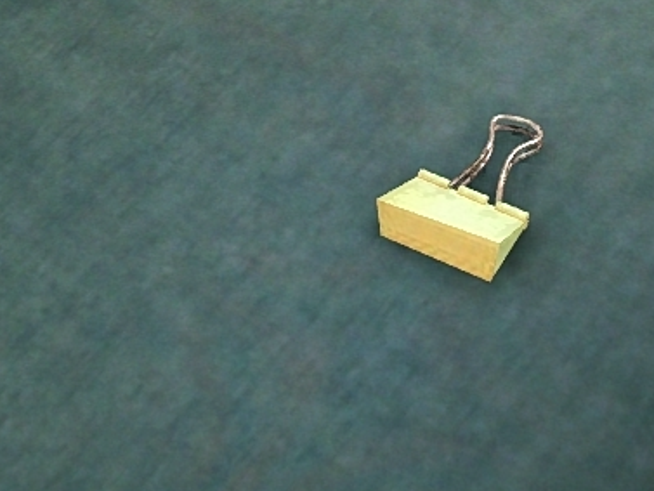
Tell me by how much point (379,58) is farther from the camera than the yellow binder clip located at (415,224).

~2.0 inches

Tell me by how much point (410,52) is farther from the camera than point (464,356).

~2.6 inches

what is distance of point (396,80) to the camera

~14.2 inches

